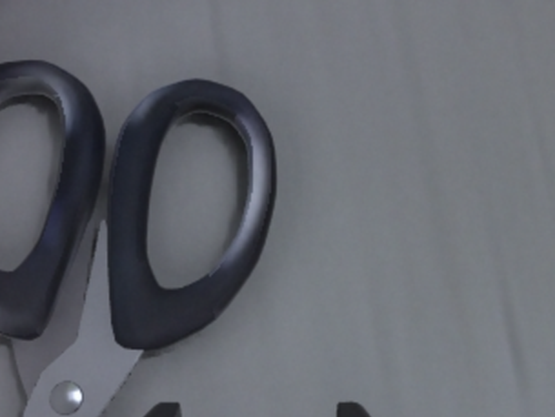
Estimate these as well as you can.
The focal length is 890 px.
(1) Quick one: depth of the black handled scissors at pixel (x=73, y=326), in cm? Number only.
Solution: 16.2
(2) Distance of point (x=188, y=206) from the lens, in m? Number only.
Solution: 0.172
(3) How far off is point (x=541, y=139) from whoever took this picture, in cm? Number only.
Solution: 17.5
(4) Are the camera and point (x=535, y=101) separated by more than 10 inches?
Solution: No
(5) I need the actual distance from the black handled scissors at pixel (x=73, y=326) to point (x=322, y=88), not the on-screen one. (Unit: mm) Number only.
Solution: 66
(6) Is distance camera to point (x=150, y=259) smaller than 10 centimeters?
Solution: No
